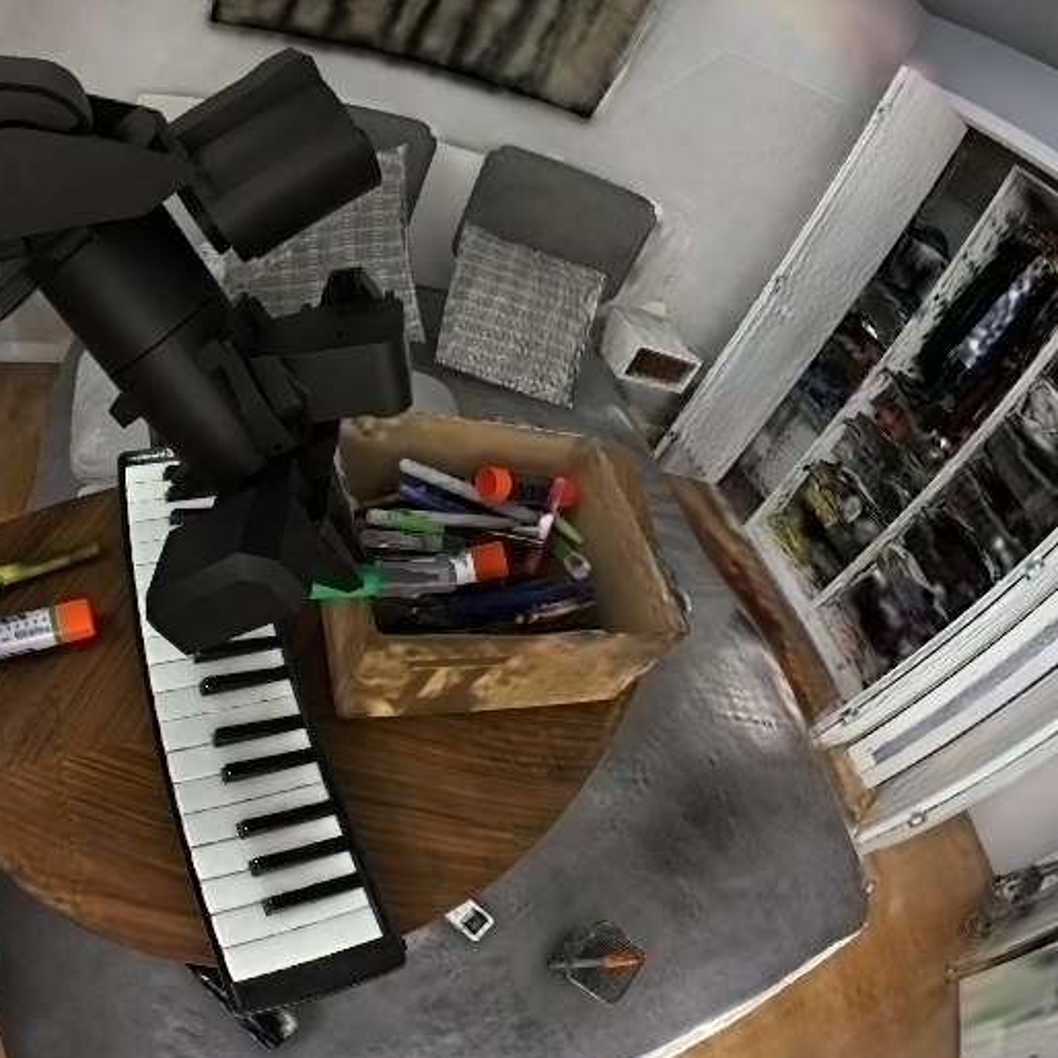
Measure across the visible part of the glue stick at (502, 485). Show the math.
Actual size ≈ 6.5 cm
Edges: (475, 482), (549, 491)
Size in pixels = √((549 − 475)² + (491 − 482)²) = 75 px
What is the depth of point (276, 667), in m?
0.36
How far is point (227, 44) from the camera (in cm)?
120.3
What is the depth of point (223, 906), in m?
0.27
